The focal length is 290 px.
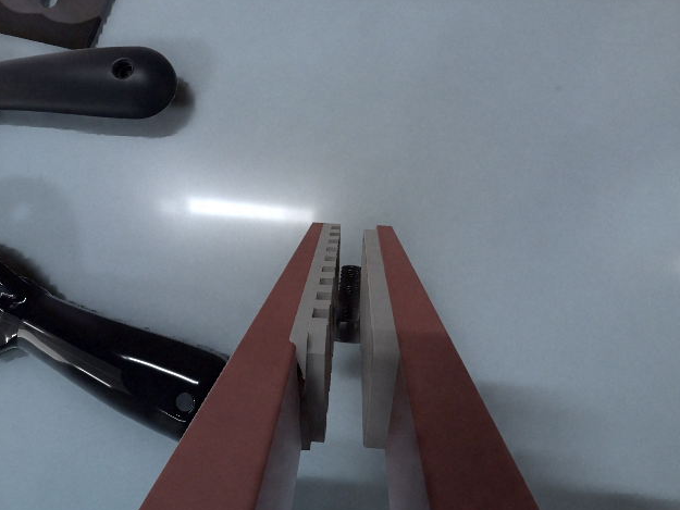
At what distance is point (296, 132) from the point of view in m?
0.108

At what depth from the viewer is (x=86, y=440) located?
93mm

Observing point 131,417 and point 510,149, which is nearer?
point 131,417

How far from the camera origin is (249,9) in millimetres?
116

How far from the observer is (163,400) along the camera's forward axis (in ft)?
0.262

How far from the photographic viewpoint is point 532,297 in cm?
9.8

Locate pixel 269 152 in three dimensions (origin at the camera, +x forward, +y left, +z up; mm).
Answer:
(107, 26, 37)

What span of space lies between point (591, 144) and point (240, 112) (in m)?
0.128

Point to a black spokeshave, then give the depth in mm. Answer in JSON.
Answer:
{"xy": [74, 86], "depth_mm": 97}

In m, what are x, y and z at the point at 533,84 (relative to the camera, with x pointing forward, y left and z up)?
(0.110, -0.072, 0.064)

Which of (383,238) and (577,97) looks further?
(577,97)

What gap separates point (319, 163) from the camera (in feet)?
0.347

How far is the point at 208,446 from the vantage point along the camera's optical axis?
22 mm

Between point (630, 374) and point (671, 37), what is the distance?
127 millimetres

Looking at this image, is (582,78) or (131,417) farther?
(582,78)

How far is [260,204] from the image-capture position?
0.340 feet

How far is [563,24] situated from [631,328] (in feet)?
0.377

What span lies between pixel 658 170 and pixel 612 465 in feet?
0.329
